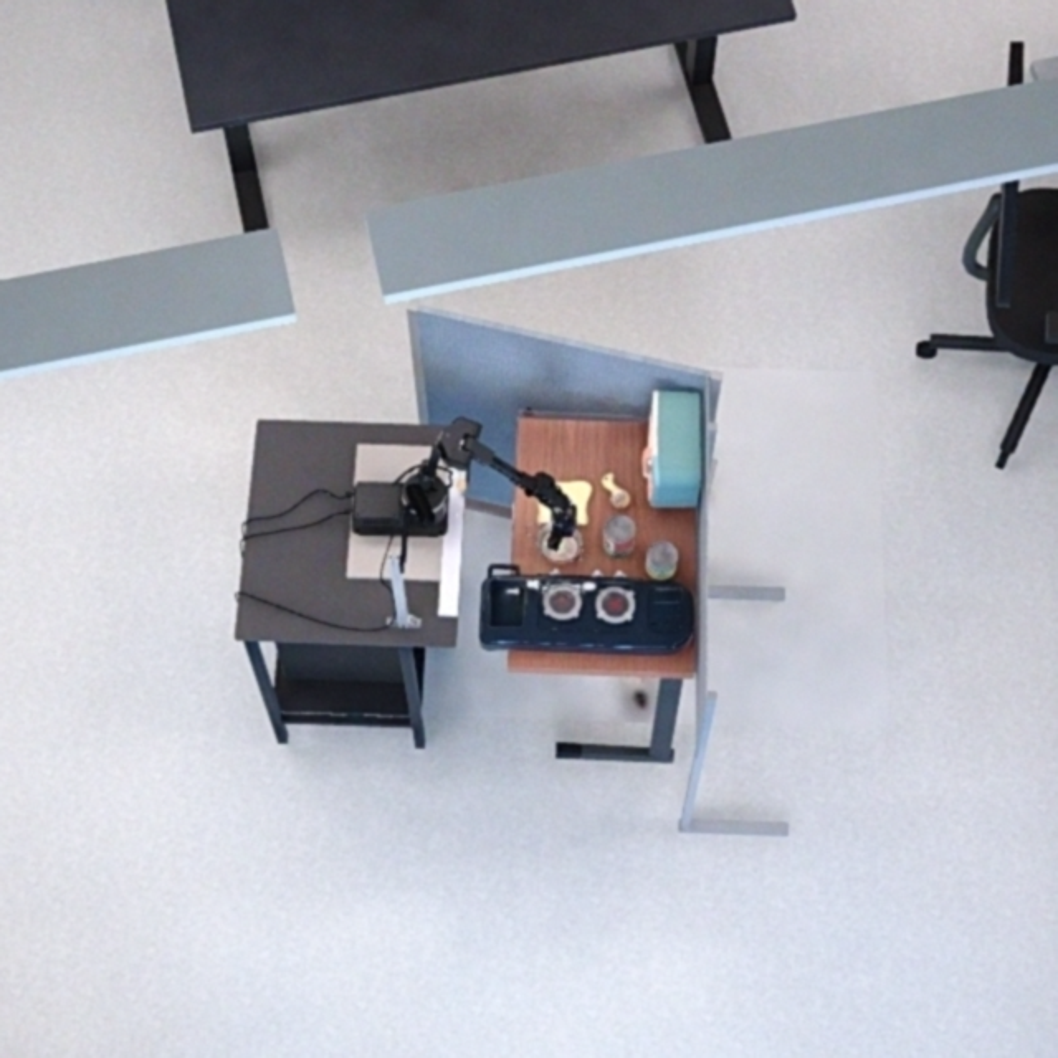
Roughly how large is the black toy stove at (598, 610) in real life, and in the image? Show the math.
Physical size ~ 45.3 cm
Opposite edges: (479, 606), (694, 614)
Size in pixels = sqrt((694 - 479)**2 + (614 - 606)**2) = 215 px
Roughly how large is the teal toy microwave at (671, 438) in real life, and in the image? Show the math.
Physical size ~ 24.9 cm
Opposite edges: (671, 392), (671, 507)
Size in pixels = 507 - 392 = 115 px
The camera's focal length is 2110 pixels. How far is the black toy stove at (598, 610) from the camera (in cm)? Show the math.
Distance = focal length * physical size / size in pixels = 2110 * 45.3 / 215 = 444.6 cm
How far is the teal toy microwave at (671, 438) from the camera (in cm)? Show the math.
Distance = focal length * physical size / size in pixels = 2110 * 24.9 / 115 = 456.9 cm
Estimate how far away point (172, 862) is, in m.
5.01
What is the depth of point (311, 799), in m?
5.07
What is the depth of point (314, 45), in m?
5.11
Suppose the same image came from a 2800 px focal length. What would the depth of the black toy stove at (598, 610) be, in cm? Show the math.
Distance = focal length * physical size / size in pixels = 2800 * 45.3 / 215 = 590.0 cm
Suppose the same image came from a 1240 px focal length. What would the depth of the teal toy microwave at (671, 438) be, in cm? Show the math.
Distance = focal length * physical size / size in pixels = 1240 * 24.9 / 115 = 268.5 cm
